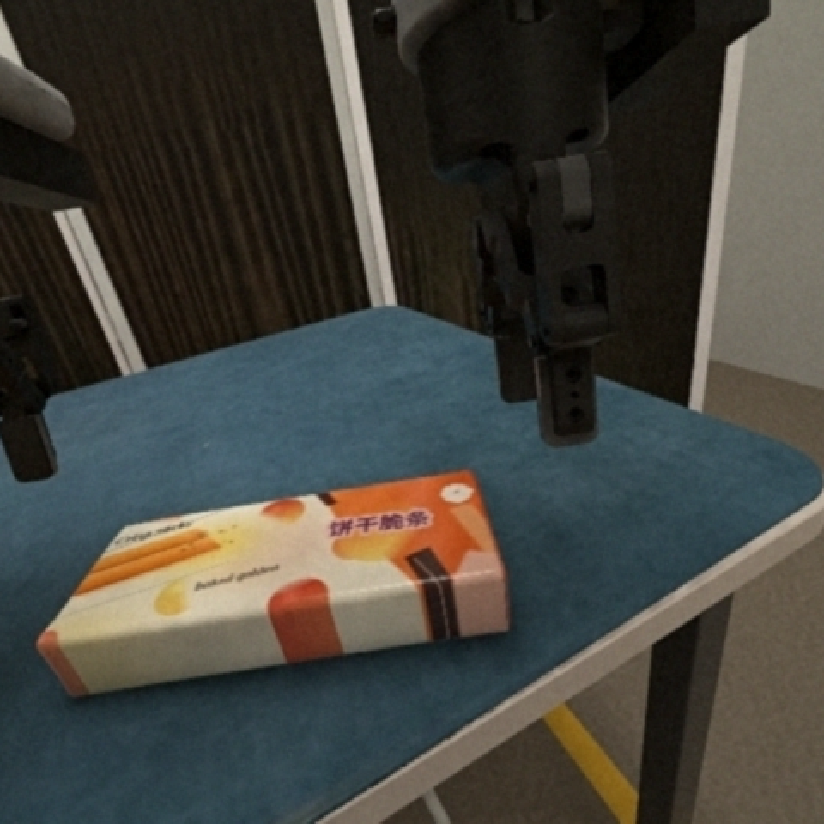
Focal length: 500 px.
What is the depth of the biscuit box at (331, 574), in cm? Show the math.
Actual size ~ 22.3 cm
Opposite edges: (56, 616), (497, 549)
Apparent size = sqrt((497 - 56)**2 + (616 - 549)**2) = 446 px
Depth = focal length * actual size / apparent size = 500 * 22.3 / 446 = 25.0 cm
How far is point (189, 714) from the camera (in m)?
0.237
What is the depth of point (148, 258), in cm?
82.4
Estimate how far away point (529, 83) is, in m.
0.179
